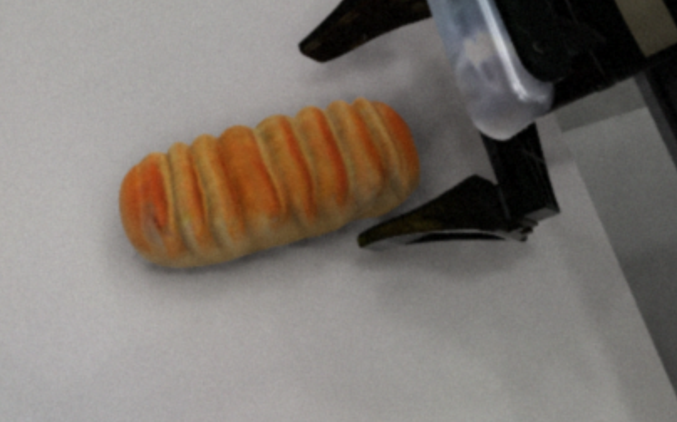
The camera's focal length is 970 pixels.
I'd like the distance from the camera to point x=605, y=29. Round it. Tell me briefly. In camera coordinates, point x=605, y=29 has a depth of 41 centimeters.
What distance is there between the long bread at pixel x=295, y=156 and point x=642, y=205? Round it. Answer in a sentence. A straight line from the long bread at pixel x=295, y=156 to point x=642, y=205 would be 64 centimeters long.
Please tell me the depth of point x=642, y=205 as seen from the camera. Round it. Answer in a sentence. In this image, the depth of point x=642, y=205 is roughly 102 centimeters.
